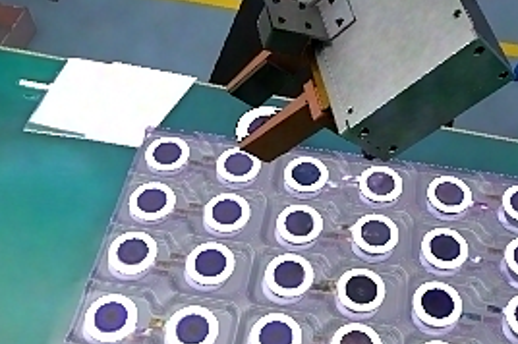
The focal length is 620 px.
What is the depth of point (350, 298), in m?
0.534
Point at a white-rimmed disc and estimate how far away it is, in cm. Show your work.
Pixel: (360, 286)
Opposite edges: (340, 303), (370, 270)
Size in pixels = sqrt((370 - 340)**2 + (303 - 270)**2) = 45 px
Real size ~ 4.1 cm
Depth = focal length * real size / size in pixels = 620 * 4.1 / 45 = 56.5 cm
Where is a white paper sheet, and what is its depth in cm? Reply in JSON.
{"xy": [130, 97], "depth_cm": 68.7}
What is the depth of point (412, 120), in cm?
32.1
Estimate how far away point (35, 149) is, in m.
0.649
